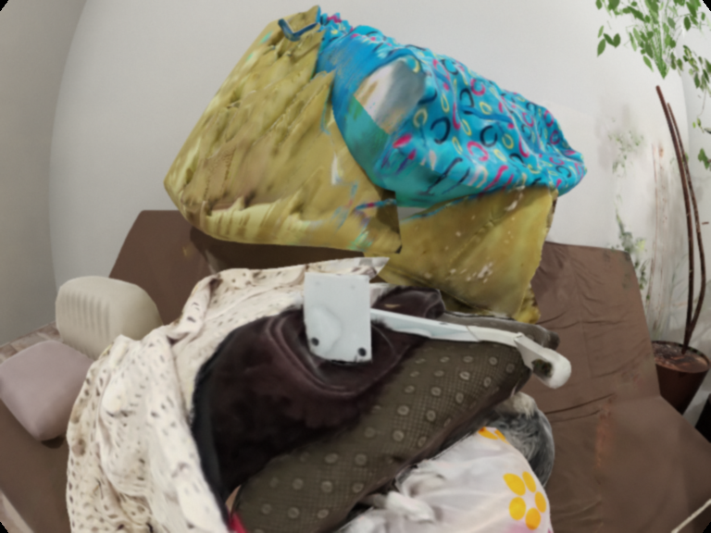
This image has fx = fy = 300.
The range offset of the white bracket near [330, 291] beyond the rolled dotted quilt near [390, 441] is 4.2 inches.
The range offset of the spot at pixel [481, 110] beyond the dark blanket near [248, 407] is 7.6 inches.
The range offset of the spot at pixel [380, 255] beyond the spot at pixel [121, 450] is 13.4 inches.
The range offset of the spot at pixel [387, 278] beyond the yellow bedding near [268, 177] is 3.2 inches.
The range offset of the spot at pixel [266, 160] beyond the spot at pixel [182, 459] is 11.1 inches.
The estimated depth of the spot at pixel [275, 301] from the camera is 13.6 inches.
